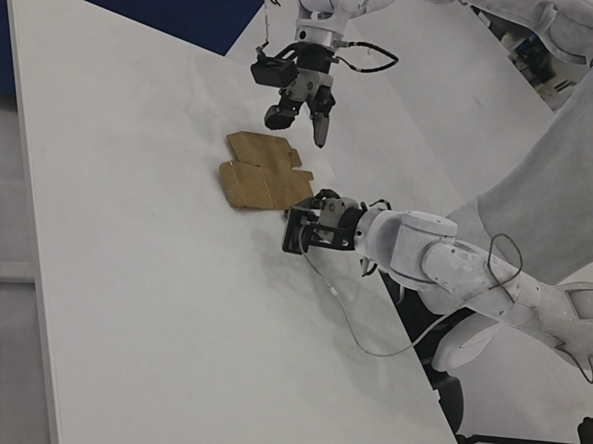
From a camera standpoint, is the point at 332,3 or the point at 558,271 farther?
the point at 558,271

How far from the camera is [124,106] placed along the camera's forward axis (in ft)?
2.567

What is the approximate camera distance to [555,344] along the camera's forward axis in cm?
78.7

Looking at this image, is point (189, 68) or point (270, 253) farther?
point (189, 68)

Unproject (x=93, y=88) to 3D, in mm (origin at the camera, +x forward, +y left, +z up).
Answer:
(762, 296, 195)

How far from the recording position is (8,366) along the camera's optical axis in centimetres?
115.7

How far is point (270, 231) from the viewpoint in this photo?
2.726ft

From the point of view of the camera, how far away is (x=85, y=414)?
1.609 feet

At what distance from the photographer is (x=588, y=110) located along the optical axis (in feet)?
2.643

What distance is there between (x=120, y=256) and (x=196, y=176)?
21.4cm

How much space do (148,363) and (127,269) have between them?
0.384 feet

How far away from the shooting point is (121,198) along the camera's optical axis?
0.673 metres

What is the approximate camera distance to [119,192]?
26.66 inches

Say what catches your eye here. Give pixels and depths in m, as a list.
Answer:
- brown flattened carton (244, 184): 0.826 m

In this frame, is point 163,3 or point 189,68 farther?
point 163,3

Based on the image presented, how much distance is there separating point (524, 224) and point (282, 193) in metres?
0.424

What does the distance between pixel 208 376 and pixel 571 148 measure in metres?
0.665

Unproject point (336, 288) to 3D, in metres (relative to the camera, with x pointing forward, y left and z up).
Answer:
(0.855, -0.066, -0.110)
